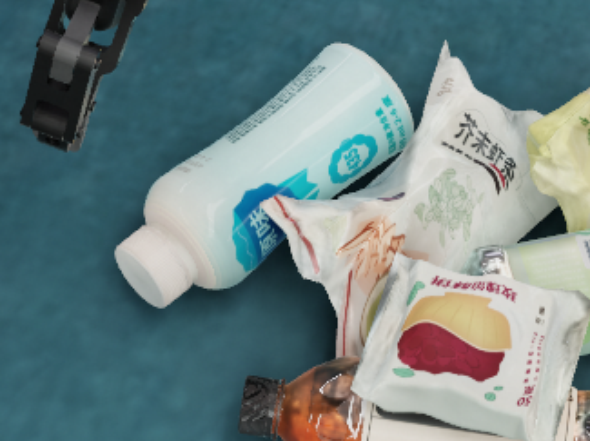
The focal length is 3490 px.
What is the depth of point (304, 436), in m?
1.747
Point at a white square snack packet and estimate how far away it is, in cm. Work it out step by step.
Position in the image: (516, 340)
Opposite edges: (372, 325), (574, 371)
Size in pixels = √((574 − 372)² + (371 − 325)²) = 207 px
Actual size ≈ 10.4 cm
Distance from the camera = focal length × actual size / size in pixels = 3490 × 10.4 / 207 = 175.3 cm
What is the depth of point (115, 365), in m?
1.810
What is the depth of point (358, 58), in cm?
183.7
